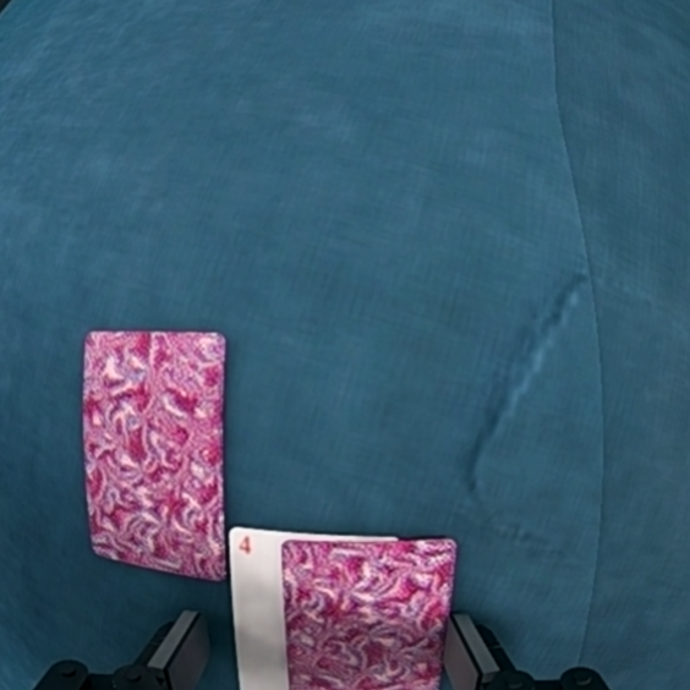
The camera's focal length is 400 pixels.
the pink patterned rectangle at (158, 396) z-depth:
124 mm
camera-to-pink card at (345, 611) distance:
115 mm
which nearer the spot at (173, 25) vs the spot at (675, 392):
The spot at (675, 392)
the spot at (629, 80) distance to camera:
133 mm
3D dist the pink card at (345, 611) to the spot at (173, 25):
263 mm
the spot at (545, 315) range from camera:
126 mm
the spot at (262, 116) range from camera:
134 mm
